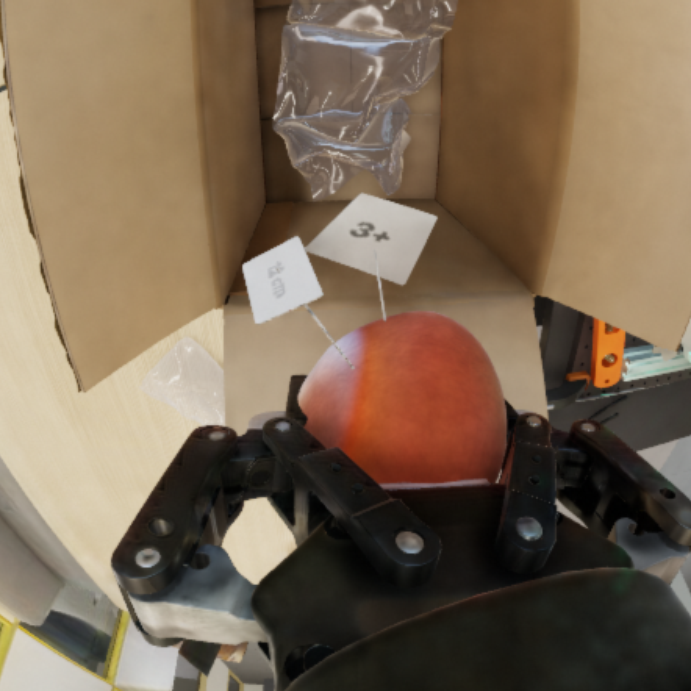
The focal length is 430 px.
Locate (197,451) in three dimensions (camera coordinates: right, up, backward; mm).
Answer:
(-38, -28, -103)

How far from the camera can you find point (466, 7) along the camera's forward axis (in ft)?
0.977

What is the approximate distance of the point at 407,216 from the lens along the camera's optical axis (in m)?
0.131

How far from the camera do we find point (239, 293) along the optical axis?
26.4cm

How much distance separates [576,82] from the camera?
0.616 ft

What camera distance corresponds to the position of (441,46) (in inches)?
14.94

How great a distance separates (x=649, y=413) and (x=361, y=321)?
0.565 metres

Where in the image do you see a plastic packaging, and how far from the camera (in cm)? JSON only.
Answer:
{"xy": [377, 19], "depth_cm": 32.1}

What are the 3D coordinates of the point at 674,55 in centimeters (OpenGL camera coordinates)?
(18.1, 15.2, -14.2)

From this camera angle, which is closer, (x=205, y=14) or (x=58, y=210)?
(x=58, y=210)

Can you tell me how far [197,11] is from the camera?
15.8 cm

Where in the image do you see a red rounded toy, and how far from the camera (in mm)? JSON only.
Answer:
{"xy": [410, 429], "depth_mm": 113}

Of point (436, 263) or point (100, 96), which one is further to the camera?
point (436, 263)

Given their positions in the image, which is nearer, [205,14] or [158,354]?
[205,14]

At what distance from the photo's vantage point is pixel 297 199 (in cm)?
46.7

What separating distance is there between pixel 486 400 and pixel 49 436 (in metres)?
0.822

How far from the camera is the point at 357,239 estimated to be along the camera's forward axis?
5.20 inches

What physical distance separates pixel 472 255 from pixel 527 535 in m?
0.279

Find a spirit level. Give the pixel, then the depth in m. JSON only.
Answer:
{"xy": [612, 346], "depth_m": 0.422}

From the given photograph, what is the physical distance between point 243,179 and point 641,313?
0.303m
